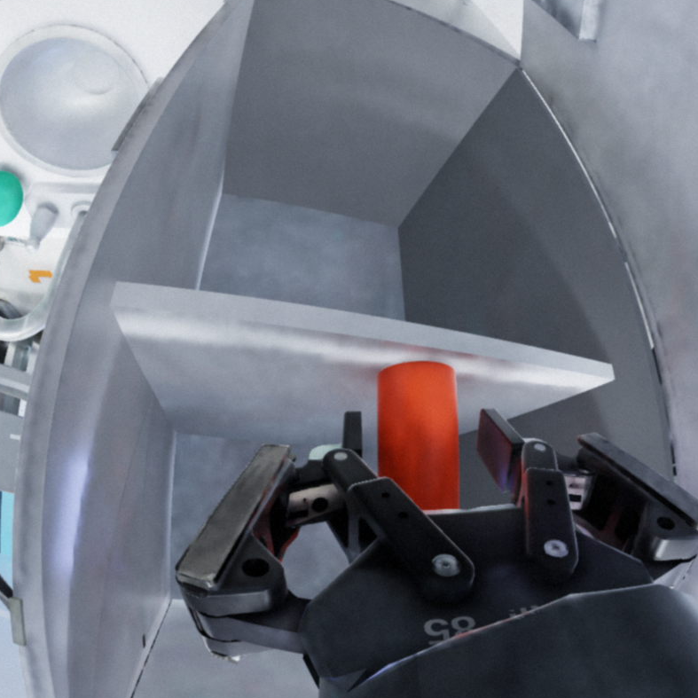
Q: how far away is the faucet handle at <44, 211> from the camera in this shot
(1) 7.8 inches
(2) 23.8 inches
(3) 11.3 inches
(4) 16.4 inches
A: (3) 11.3 inches
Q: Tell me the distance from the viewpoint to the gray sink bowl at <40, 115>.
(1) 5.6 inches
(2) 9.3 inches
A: (2) 9.3 inches
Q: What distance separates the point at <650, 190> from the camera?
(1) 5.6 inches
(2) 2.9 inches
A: (1) 5.6 inches
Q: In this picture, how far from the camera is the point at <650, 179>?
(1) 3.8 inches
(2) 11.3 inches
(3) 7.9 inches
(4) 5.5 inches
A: (4) 5.5 inches
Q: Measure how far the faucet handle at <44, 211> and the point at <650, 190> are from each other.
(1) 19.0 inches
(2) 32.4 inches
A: (1) 19.0 inches
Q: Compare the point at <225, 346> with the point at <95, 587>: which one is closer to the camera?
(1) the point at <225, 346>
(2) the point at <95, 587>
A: (2) the point at <95, 587>
